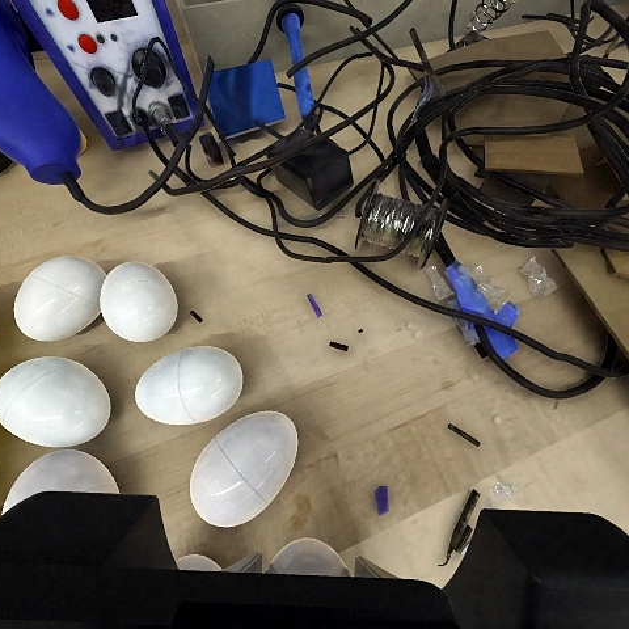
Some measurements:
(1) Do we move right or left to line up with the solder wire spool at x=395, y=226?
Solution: right
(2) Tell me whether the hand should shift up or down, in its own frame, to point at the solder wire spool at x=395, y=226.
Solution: up
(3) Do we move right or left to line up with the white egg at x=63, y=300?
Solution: left
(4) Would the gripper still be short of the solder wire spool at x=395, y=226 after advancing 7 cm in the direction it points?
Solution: Yes.
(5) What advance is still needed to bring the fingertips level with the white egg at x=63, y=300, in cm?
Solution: 7.6
